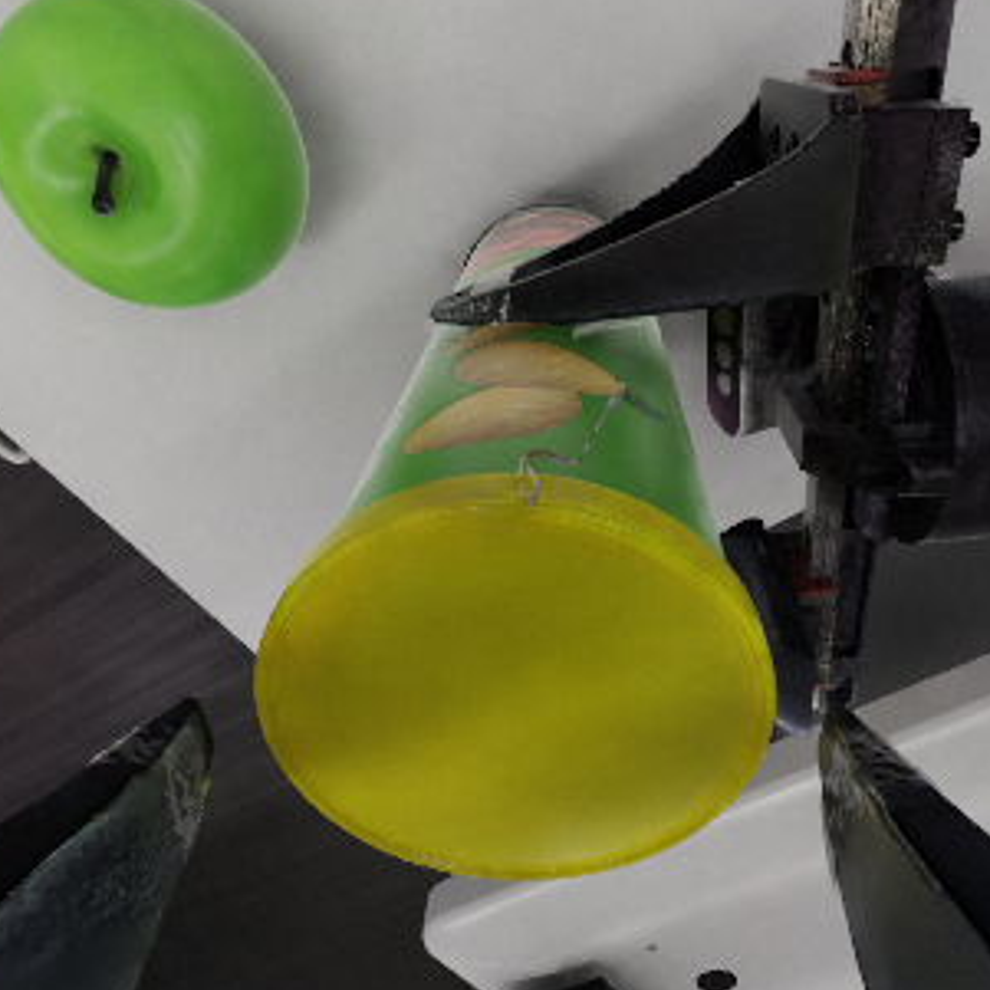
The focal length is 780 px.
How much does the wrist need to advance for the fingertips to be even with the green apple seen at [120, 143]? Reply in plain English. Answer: The axial distance from the jaws to the green apple seen at [120, 143] is 5.4 inches.
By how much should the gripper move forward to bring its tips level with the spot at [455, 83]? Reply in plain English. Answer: The approach-axis offset between the TCP and the spot at [455, 83] is 8.1 inches.
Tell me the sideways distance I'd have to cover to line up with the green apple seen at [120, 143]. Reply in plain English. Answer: The side-to-side move that centers the gripper on the green apple seen at [120, 143] is 4.1 inches left.
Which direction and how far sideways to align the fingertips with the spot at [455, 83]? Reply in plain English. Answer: To be in line with the spot at [455, 83], the fingertips should slide 1.2 inches left.
